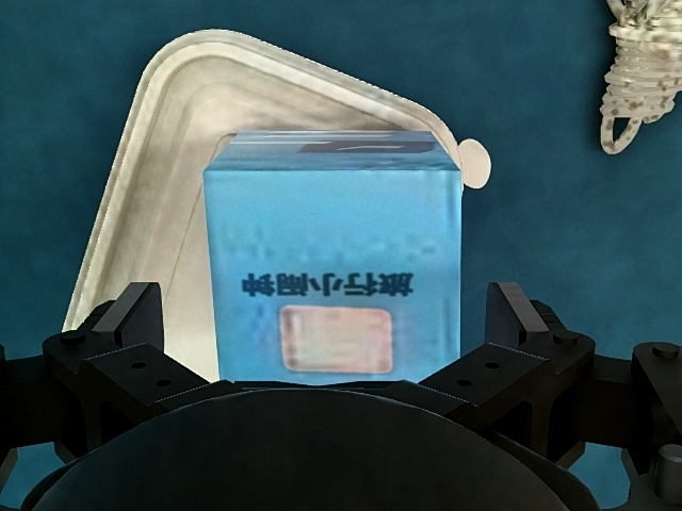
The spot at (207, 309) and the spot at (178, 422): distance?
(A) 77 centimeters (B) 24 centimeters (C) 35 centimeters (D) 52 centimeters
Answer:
B
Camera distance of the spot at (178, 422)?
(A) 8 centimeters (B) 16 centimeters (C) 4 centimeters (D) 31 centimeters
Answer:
A
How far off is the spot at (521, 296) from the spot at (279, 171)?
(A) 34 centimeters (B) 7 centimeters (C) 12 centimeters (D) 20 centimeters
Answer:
B
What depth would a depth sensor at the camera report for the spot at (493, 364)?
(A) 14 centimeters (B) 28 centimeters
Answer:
A
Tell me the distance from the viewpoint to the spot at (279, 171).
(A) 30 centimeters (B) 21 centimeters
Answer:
B
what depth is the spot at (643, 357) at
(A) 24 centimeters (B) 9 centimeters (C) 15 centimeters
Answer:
C
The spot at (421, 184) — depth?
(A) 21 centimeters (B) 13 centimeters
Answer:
A
